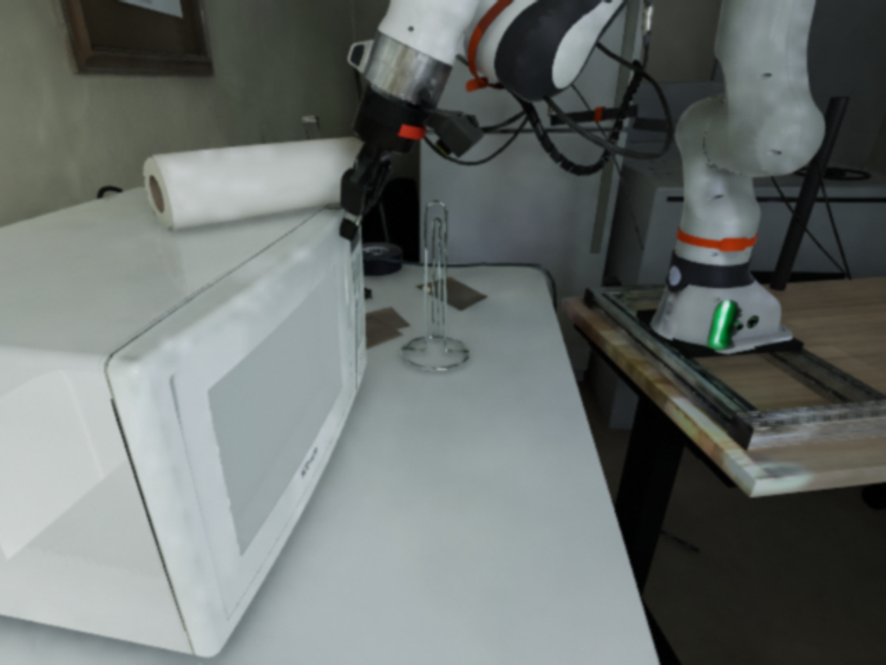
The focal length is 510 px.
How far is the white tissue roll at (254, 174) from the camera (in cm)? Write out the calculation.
True span ≈ 8.3 cm
Opposite edges: (252, 145), (259, 215)
Span in pixels = √((259 - 252)² + (215 - 145)²) = 70 px
Distance from the camera = focal length × true span / span in pixels = 510 × 8.3 / 70 = 60.5 cm
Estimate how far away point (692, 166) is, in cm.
83.3
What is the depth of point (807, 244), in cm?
157.1
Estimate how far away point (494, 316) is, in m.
1.113
